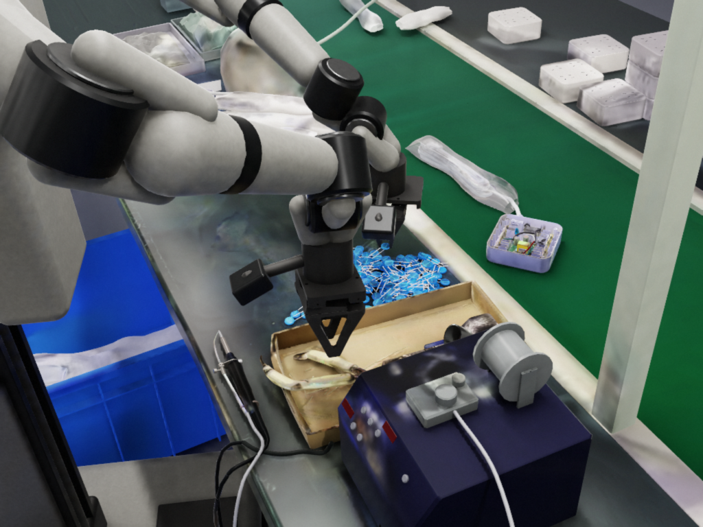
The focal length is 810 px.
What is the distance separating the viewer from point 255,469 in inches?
36.04

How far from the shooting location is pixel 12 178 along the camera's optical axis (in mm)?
871

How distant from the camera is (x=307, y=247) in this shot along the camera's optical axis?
871 millimetres

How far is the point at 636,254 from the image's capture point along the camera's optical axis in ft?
2.60

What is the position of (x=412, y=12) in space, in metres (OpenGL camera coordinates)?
(0.153, 0.634, -2.032)

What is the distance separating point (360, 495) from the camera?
0.88 meters

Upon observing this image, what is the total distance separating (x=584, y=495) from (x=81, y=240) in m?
0.71

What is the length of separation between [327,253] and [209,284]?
0.38 metres

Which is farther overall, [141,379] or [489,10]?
[489,10]

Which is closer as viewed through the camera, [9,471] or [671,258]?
[671,258]

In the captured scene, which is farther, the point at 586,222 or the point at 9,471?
the point at 586,222

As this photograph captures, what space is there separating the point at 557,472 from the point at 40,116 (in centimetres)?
56.3

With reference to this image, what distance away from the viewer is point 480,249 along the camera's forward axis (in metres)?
1.24

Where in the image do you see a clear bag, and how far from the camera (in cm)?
(482, 180), 133.5 cm

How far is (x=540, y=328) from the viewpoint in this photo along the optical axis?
1.08 m

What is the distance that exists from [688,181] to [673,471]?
1.122 ft

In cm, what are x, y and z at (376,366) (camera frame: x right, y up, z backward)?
(3.2, -13.2, -103.3)

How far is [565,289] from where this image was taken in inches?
45.50
